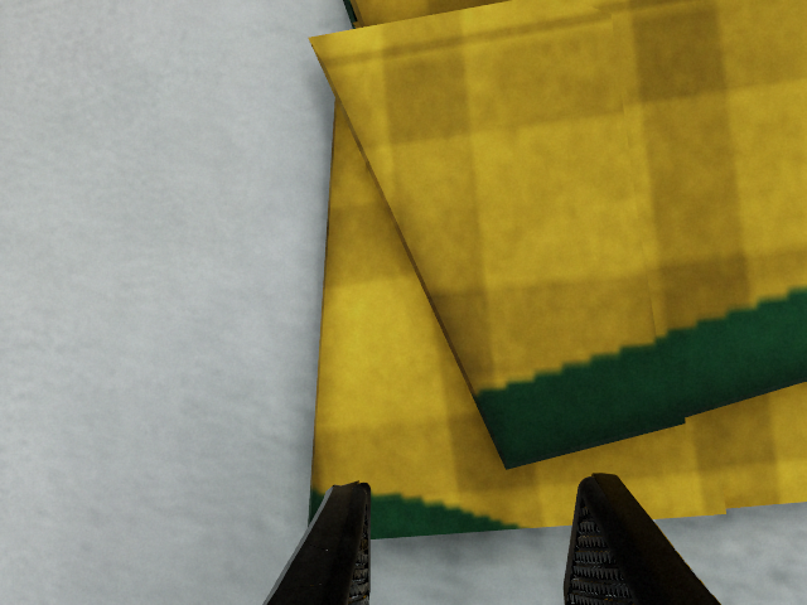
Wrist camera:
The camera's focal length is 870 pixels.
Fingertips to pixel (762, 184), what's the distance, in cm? 7.3 centimetres
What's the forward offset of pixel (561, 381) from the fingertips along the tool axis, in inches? 1.4 inches
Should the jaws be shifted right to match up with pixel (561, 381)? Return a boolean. true
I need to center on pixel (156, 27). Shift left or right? left
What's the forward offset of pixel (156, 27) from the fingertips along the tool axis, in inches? 3.8 inches
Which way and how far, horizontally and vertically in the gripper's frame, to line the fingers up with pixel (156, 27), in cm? 5.9 centimetres to the left and 4.9 centimetres up
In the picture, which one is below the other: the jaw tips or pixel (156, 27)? the jaw tips
